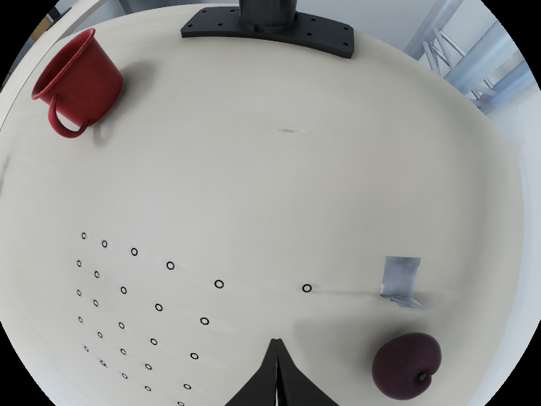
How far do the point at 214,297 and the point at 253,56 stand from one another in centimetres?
21.1

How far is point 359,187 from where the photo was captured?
0.14 meters

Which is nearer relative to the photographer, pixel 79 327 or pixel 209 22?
pixel 79 327

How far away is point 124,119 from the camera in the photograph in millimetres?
147

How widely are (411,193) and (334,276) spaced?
3.74 inches

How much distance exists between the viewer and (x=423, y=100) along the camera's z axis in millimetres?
162

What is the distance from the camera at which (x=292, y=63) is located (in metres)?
0.16

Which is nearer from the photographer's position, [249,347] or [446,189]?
[249,347]

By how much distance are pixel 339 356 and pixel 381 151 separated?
166mm

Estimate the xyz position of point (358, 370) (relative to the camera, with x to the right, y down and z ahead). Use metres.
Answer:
(0.072, 0.135, 0.113)

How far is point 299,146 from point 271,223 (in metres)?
0.06

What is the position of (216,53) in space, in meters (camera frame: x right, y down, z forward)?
(-0.055, -0.153, 0.163)

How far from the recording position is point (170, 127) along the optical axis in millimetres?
145

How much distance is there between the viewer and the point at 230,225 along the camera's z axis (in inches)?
5.22

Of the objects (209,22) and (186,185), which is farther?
(209,22)

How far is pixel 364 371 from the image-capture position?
0.11 meters

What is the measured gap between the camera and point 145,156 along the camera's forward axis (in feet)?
0.46
